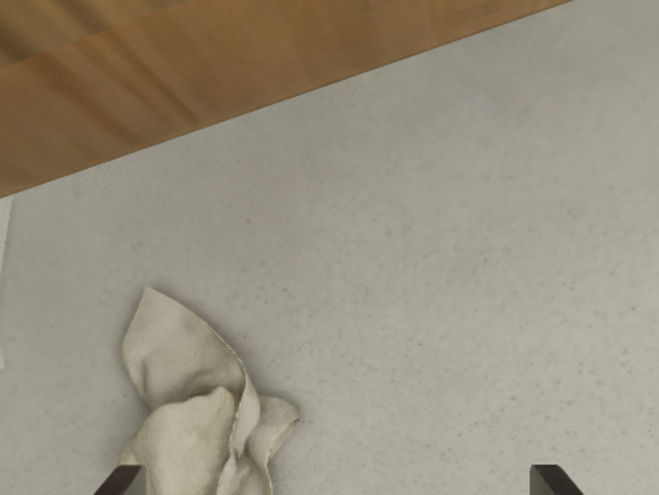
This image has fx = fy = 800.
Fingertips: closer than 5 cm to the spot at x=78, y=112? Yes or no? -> no
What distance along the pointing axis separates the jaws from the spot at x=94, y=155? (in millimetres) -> 33
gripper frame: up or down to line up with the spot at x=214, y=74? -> up
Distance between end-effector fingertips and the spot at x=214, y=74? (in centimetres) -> 10.7
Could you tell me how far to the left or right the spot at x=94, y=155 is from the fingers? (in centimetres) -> 6.9 to the left
